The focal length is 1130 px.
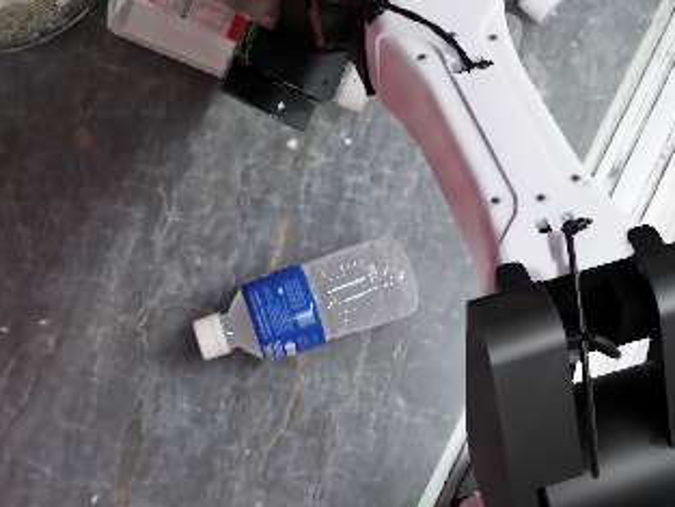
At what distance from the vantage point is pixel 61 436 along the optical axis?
0.828 meters

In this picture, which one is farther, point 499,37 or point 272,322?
point 272,322

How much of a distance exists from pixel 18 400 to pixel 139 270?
0.131 meters

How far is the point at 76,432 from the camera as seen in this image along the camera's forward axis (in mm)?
829

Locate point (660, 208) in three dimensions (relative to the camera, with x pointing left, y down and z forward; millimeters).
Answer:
(-251, -35, 889)

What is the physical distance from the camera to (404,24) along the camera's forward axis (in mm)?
512

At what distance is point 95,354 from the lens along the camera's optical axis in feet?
2.756

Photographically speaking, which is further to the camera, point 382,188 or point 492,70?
point 382,188

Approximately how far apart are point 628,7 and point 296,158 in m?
0.294

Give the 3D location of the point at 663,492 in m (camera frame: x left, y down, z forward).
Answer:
(-0.125, 0.092, 0.438)

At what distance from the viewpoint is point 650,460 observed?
435 mm

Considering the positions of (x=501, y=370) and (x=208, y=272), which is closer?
(x=501, y=370)

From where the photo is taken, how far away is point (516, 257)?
1.388 ft

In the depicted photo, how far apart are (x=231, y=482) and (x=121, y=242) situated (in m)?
0.198

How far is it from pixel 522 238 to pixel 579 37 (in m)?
0.522

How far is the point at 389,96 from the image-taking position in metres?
0.537

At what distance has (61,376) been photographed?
83.5 centimetres
